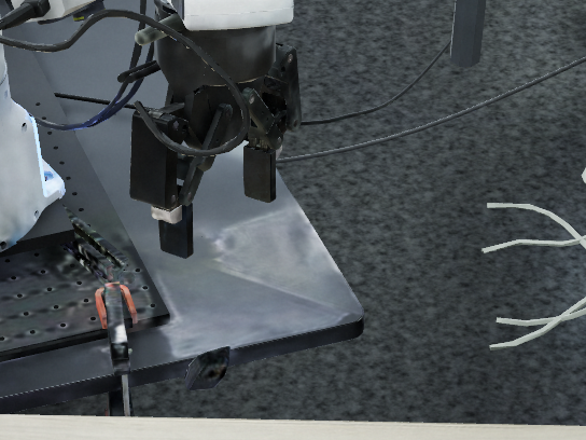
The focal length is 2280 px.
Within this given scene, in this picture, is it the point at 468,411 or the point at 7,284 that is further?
the point at 468,411

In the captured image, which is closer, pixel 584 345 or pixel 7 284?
pixel 7 284

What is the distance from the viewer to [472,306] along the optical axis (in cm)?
309.5

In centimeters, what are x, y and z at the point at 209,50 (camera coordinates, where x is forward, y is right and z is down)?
(137.7, -5.0, -10.3)

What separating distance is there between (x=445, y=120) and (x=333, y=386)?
896 millimetres

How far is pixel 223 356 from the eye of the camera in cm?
184.0

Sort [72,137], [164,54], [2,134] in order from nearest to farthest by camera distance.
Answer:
1. [164,54]
2. [2,134]
3. [72,137]

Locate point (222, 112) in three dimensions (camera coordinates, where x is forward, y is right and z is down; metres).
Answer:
(1.408, -0.044, -0.066)

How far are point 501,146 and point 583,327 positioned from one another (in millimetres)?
431

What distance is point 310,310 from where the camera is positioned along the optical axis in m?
1.90

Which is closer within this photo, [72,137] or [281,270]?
[281,270]

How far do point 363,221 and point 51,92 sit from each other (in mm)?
1155

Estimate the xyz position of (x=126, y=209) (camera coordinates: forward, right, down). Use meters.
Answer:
(2.016, -0.147, -0.009)

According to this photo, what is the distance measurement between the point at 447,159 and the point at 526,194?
14.1 centimetres

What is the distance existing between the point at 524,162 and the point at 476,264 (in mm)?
261

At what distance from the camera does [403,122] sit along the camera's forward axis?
3.45m

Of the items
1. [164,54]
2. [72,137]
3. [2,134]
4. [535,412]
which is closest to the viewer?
[164,54]

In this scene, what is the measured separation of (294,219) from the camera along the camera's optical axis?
2.00 m

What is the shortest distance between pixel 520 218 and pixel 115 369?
60.54 inches

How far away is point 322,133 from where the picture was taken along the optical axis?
134.88 inches

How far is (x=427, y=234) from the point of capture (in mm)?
3225

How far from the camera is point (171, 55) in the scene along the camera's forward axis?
1.39m

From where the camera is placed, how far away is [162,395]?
9.668 feet
